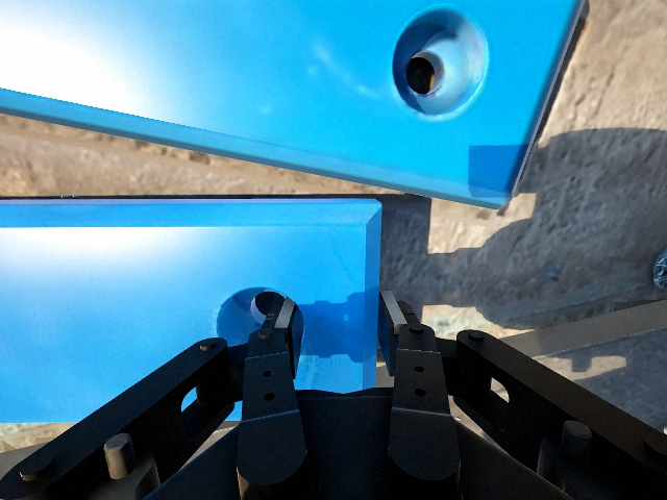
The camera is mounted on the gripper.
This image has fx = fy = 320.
1. Need the farther of point (550,338) and point (435,185) from the camera.
point (550,338)
2. what depth is point (433,146) at
Use inches.
5.8
3. Pick the farther one: point (272,302) or point (246,433).
point (272,302)
4. From where this photo was taken, how far away is point (182,488) (inches)?
2.3
5. Point (182,488) and point (637,407): distance (inches)?
10.7
